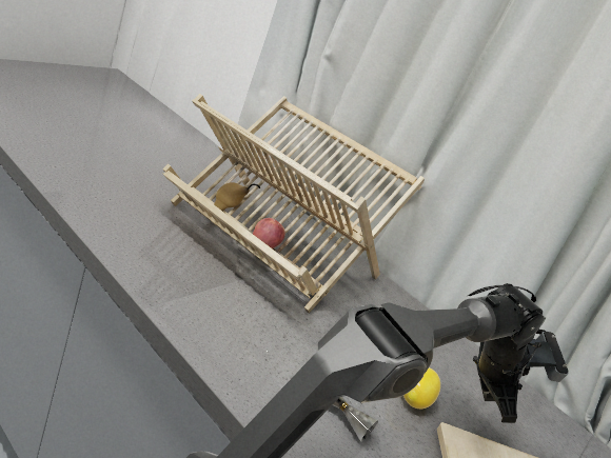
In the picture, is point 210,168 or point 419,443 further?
point 210,168

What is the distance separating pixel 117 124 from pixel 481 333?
1.19 meters

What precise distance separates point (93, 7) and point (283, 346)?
4.517 feet

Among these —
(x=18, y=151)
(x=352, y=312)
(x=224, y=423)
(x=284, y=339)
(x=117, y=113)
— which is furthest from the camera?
(x=117, y=113)

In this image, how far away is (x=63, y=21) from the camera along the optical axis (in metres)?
1.73

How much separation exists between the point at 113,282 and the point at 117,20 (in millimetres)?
1226

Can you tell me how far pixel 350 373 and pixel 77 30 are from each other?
1627 millimetres

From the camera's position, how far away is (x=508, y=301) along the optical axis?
0.77 metres

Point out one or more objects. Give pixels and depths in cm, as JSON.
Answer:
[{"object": "dish rack", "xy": [237, 143], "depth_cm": 122.3}]

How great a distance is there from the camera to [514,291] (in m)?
0.81

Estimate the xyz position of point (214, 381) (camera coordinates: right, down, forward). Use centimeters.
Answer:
(-14.2, 23.5, 87.8)

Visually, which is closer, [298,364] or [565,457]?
[298,364]

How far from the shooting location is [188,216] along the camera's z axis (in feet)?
4.16

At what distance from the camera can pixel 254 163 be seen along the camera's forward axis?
4.060 feet

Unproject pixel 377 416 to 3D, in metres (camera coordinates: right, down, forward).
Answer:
(0.117, 0.307, 0.954)

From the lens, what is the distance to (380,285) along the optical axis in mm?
1329

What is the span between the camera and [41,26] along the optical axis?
5.525 ft

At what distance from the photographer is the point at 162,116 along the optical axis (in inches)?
68.11
